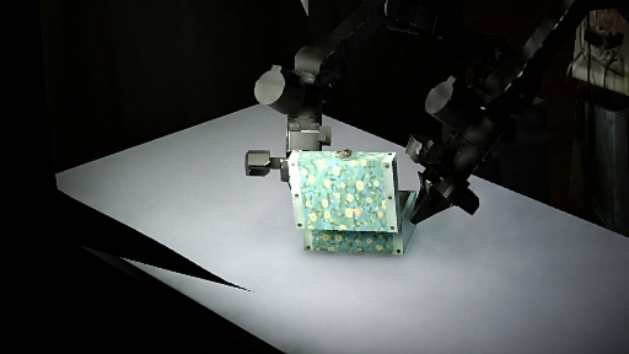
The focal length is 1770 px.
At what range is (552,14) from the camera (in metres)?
2.722

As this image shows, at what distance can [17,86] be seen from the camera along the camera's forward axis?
265.0 centimetres

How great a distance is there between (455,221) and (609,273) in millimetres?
305

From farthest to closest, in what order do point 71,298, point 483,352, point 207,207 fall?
point 71,298
point 207,207
point 483,352

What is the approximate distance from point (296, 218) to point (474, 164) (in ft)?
0.942

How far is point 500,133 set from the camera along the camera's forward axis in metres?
2.718

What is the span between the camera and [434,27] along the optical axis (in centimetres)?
306.4

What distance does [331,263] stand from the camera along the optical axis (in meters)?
2.732

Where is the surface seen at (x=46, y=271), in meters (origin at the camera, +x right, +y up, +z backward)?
(-0.476, -0.167, -3.131)

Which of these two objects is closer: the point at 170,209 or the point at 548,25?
the point at 548,25

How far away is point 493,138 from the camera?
8.904ft

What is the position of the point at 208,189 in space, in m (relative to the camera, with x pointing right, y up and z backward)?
(-0.182, -0.022, -3.028)

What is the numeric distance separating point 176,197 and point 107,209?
0.119m

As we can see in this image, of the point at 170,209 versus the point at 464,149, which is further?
the point at 170,209

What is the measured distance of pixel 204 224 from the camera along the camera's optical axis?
290.0cm

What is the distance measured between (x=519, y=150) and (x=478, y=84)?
56.8cm

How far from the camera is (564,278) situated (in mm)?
2628
